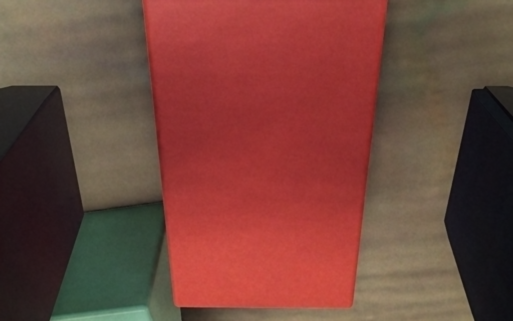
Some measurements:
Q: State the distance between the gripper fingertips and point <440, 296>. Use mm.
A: Approximately 78 mm
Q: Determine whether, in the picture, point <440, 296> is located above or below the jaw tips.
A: Below
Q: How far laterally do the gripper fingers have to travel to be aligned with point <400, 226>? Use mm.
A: Right: 30 mm
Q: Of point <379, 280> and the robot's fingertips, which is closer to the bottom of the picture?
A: Point <379, 280>
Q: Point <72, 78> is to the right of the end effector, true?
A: No
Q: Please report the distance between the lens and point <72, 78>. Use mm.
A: Approximately 113 mm
